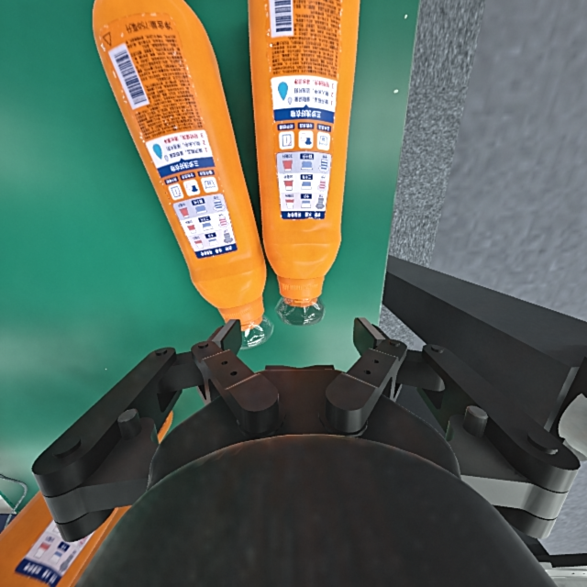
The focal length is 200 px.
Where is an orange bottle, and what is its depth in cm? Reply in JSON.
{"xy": [310, 105], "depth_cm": 15.5}
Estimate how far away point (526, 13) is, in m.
0.745
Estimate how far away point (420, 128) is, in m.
0.865
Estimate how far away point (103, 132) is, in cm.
21.9
